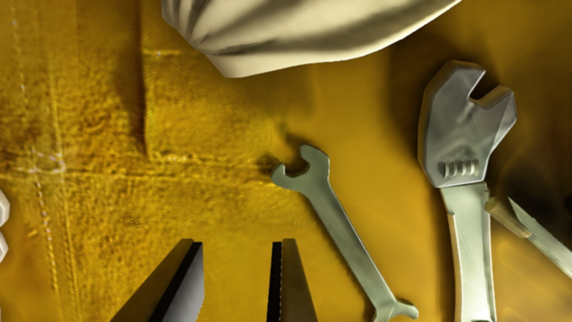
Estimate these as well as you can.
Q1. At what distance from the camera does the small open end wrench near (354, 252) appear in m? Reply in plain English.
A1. The camera is 0.224 metres from the small open end wrench near (354, 252).

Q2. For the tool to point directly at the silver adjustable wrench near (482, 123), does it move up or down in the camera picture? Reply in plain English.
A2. I'd say up.

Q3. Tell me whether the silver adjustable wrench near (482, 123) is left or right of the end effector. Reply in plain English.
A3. Looks like right.

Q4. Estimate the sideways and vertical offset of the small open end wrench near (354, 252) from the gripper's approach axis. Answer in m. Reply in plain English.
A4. To line the gripper up with the small open end wrench near (354, 252) in its own frame, it should move 0.049 metres right and 0.020 metres down.

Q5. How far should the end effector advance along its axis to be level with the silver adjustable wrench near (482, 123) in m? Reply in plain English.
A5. 0.043 metres from the fingertips.

